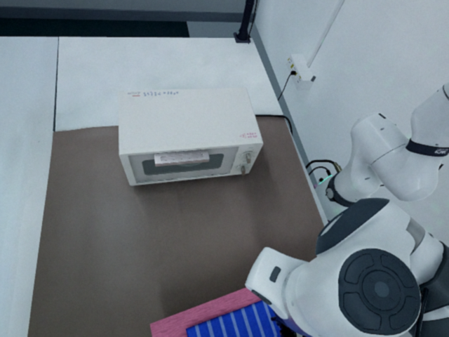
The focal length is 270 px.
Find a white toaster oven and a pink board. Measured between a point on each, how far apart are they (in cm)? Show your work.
White toaster oven: pixel (168, 133), depth ≈ 67.6 cm
Pink board: pixel (226, 302), depth ≈ 59.4 cm
Offset across the image ≈ 40.9 cm
Depth offset = 67.6 − 59.4 = 8.2 cm
Distance = √(offset across the image² + depth offset²) = √(40.9² + 8.2²) = 41.7 cm
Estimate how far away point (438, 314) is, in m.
0.270
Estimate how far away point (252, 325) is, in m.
0.576
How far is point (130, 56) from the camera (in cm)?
106.5
